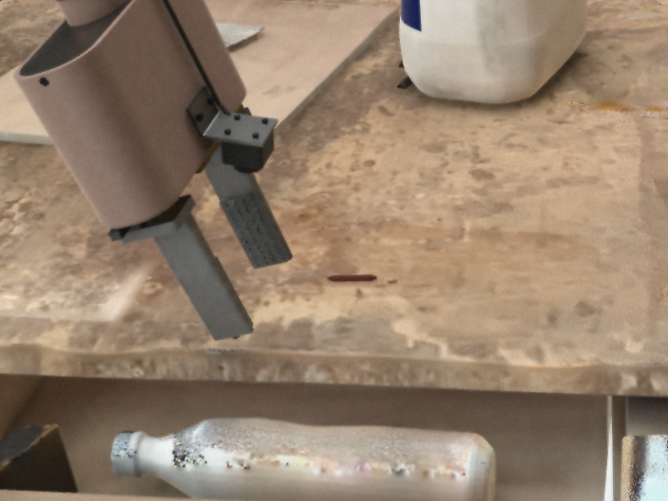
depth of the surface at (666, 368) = 95 cm
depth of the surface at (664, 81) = 136 cm
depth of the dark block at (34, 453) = 99 cm
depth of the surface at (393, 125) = 131 cm
